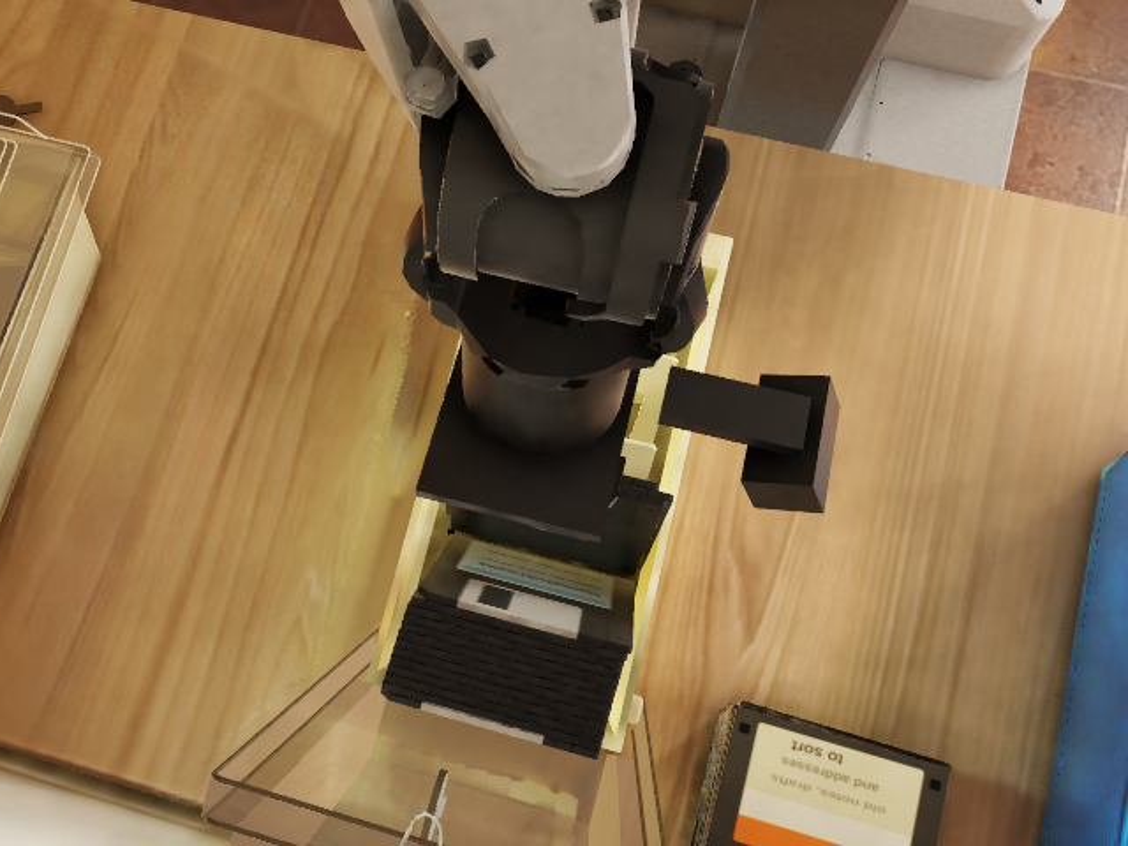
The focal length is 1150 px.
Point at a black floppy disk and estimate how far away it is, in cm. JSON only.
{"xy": [482, 663], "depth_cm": 47.0}
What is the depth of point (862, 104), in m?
1.27
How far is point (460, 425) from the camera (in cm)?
40.2
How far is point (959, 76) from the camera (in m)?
1.27
